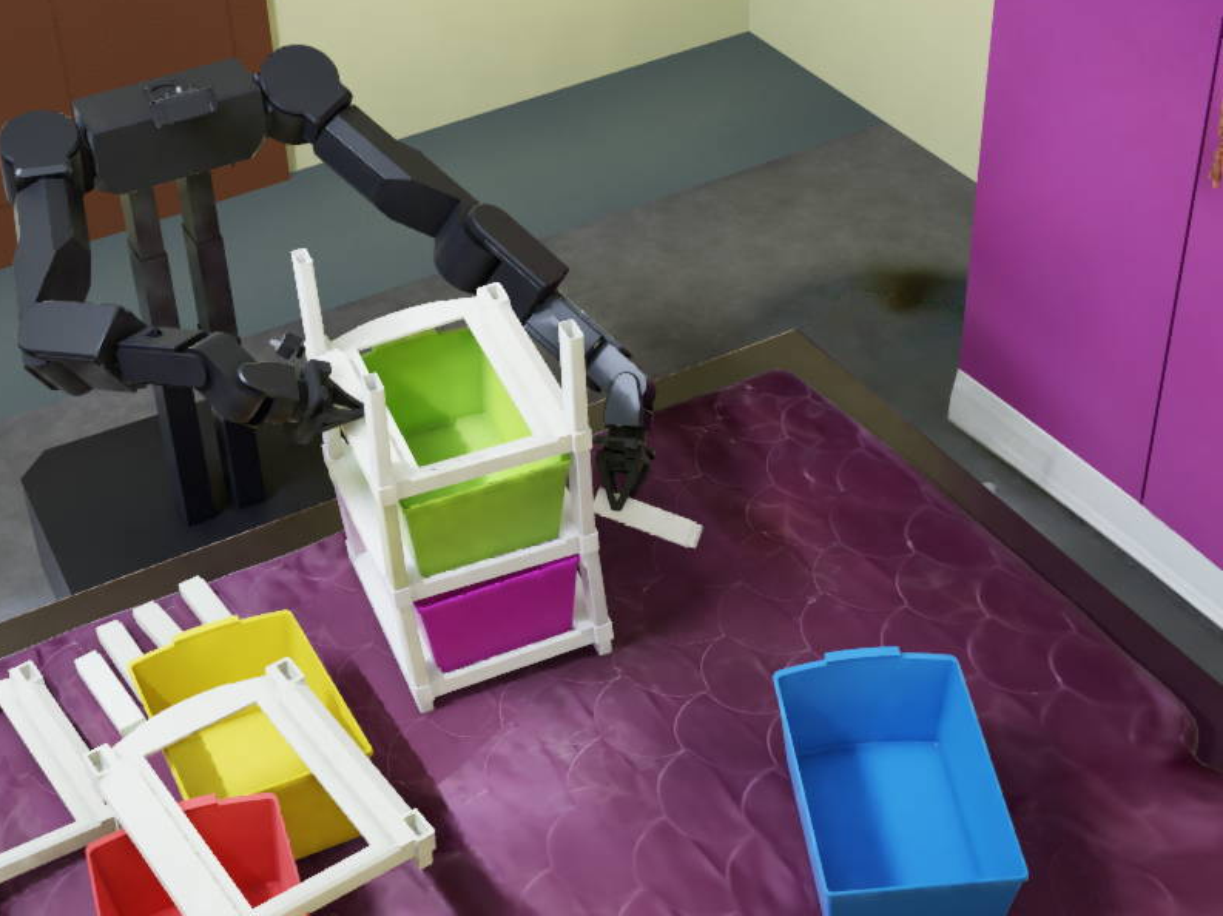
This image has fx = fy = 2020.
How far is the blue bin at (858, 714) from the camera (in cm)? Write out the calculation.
True span ≈ 24.4 cm
Edges: (799, 810), (993, 766)
Span in the image = √((993 - 799)² + (810 - 766)²) = 199 px
Depth = focal length × true span / span in the image = 2020 × 24.4 / 199 = 247.7 cm
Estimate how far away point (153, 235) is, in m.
3.20
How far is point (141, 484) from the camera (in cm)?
362.5
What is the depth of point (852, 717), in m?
2.60
